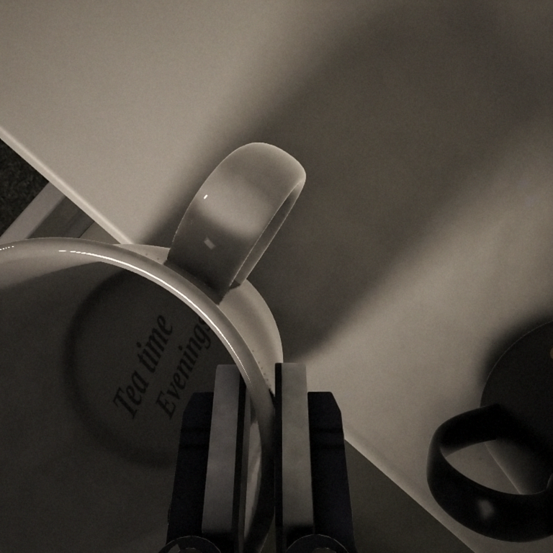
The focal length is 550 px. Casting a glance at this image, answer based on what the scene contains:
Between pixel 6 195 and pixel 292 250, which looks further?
pixel 6 195

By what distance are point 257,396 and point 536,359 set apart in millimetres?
165

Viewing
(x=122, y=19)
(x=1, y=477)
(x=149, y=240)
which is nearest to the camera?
(x=1, y=477)

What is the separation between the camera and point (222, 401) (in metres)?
0.110

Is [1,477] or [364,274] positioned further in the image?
[364,274]

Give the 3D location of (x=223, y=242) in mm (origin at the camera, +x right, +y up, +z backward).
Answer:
(-11, 7, -118)

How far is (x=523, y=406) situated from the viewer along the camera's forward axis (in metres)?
0.220

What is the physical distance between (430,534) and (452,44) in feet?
1.519

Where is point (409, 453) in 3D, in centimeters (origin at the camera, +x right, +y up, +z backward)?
(6.3, -8.3, -26.1)

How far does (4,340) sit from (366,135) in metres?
0.149

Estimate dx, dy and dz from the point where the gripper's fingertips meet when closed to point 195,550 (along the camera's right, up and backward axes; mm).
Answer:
(-9, -16, 41)

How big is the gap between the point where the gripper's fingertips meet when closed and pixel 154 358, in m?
0.088

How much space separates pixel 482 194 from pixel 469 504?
12.1 centimetres

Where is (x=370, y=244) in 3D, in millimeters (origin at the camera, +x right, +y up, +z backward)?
(39, 13, -232)

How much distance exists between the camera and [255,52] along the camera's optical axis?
208 mm

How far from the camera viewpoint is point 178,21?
0.666 feet

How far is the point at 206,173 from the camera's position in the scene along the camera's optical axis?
21.8 cm

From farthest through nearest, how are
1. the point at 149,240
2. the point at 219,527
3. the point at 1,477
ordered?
the point at 149,240
the point at 1,477
the point at 219,527

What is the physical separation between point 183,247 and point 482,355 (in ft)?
0.576

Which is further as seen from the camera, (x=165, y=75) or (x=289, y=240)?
(x=289, y=240)

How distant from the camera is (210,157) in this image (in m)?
0.217

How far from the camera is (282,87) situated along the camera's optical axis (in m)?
0.212

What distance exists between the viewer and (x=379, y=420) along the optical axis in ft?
0.836

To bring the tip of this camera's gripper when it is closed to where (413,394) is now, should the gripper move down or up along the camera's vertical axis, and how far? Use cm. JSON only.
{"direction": "down", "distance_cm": 2.8}

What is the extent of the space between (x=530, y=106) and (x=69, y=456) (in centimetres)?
21.6

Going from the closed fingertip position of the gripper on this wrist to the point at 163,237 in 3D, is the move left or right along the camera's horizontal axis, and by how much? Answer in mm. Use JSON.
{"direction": "left", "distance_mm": 43}

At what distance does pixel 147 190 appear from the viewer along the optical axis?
0.218 metres
